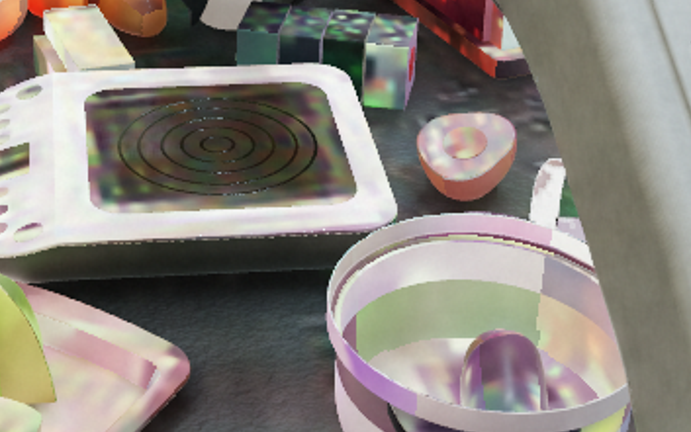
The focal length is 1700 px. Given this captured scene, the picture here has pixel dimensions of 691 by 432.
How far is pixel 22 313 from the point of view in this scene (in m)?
0.62

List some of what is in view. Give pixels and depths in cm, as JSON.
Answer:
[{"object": "white induction stove", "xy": [83, 174], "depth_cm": 72.5}, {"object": "red box", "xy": [507, 55], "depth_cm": 89.2}]

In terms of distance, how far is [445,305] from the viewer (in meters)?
0.67

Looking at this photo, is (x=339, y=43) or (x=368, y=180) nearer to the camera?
(x=368, y=180)

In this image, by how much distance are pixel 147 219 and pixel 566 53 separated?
0.991ft

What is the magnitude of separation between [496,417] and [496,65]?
36.2 centimetres

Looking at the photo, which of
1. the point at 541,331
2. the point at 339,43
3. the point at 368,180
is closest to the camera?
the point at 541,331

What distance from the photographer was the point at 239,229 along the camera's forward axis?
69.2 centimetres

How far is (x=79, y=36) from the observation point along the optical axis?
2.775ft

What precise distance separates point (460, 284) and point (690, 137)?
281mm

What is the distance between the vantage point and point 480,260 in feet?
2.18

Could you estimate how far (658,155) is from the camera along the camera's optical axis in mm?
392

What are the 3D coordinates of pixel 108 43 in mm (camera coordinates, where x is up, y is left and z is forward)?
(86, 118, 839)

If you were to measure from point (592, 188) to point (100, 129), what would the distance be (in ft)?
1.24

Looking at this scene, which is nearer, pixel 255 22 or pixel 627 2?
pixel 627 2

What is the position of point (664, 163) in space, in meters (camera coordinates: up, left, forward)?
(0.012, -0.072, 0.391)

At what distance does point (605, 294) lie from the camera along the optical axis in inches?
16.60

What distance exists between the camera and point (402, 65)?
0.85 metres
